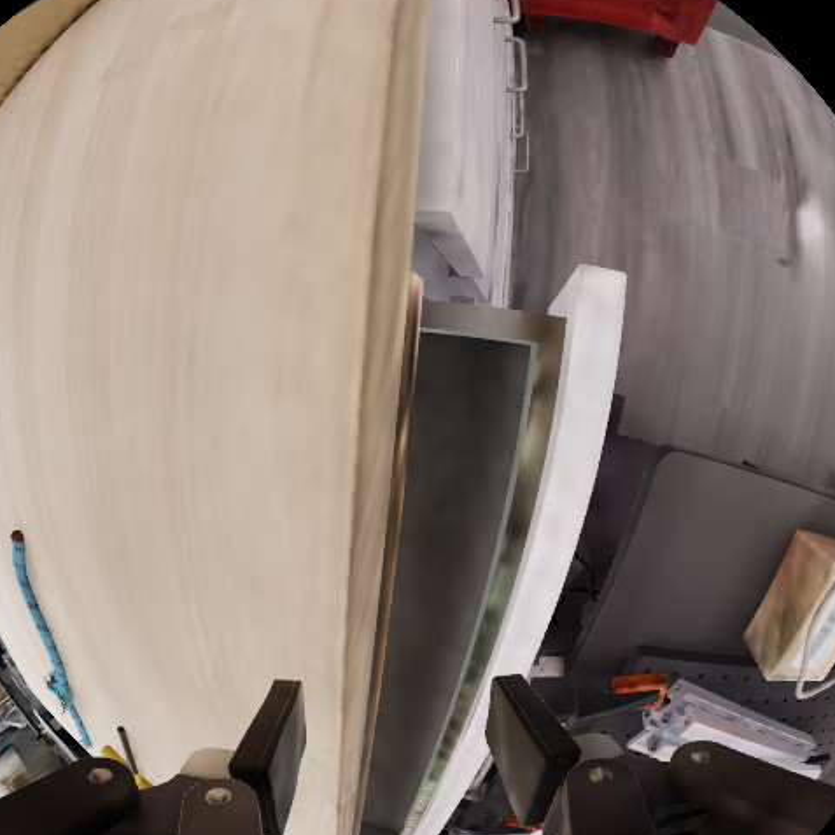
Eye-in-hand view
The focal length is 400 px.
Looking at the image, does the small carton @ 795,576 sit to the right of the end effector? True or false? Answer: True.
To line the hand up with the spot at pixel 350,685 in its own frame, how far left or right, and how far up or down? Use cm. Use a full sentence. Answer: It's 1.6 centimetres to the left and 2.3 centimetres down in the gripper's frame.
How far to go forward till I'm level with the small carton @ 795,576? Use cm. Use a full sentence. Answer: The remaining forward travel before the fingers are even with the small carton @ 795,576 is 5.7 centimetres.
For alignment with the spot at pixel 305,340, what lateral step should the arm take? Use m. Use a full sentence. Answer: To line the gripper up with the spot at pixel 305,340, it needs to move 0.024 metres to the left.
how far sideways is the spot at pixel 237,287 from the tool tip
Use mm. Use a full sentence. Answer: The TCP must translate sideways to align with the spot at pixel 237,287, by 45 millimetres to the left.
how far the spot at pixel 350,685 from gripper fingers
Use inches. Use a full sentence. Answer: The distance from the fingertips to the spot at pixel 350,685 is 2.3 inches.
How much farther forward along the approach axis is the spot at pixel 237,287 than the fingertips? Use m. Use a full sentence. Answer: The approach depth from the fingertips to the spot at pixel 237,287 is about 0.008 metres.
